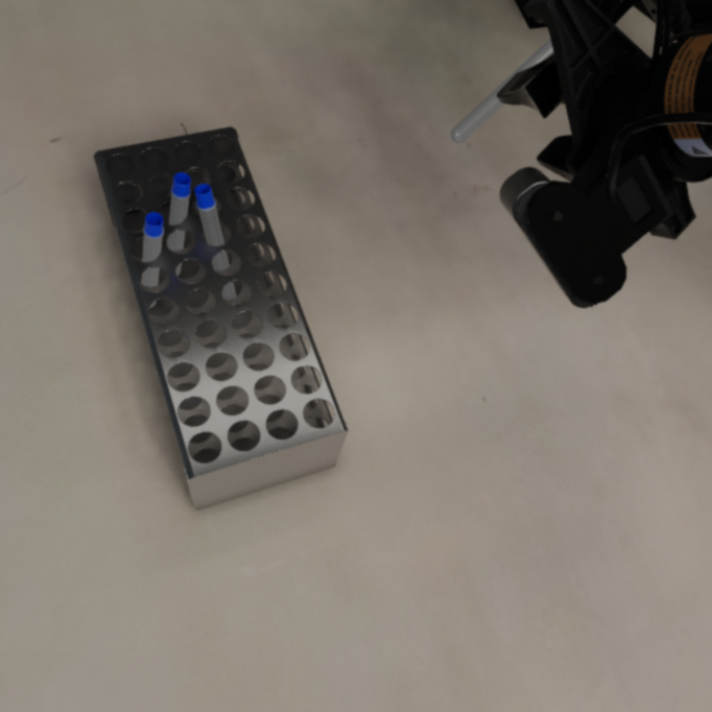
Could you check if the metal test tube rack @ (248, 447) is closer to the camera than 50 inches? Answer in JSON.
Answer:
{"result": true}
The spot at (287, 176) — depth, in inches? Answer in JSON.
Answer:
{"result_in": 27.1}
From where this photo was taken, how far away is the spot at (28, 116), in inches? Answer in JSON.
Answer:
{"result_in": 26.8}
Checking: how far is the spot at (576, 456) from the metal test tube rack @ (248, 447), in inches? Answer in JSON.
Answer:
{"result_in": 10.5}
